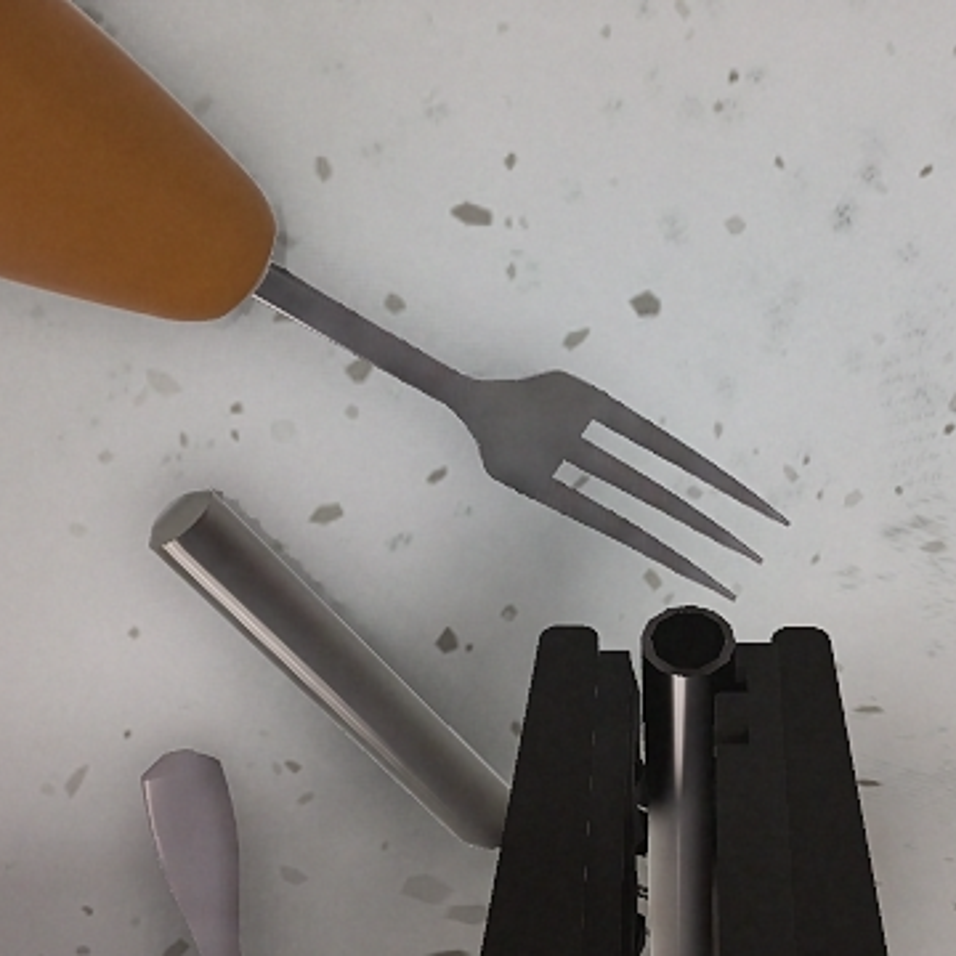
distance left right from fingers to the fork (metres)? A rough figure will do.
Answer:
left 0.06 meters
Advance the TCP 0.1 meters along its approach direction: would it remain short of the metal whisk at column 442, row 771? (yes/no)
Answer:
no
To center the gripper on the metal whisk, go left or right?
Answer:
left
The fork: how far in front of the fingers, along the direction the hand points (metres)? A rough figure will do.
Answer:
roughly 0.06 meters
